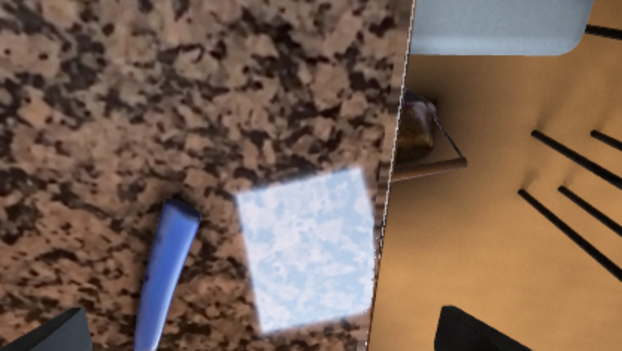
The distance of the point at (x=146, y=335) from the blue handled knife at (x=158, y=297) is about 3.1 cm.
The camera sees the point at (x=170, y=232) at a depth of 22.4 cm.
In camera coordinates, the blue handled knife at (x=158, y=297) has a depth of 24.2 cm.
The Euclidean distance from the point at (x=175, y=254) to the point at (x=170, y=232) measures 1.4 cm.
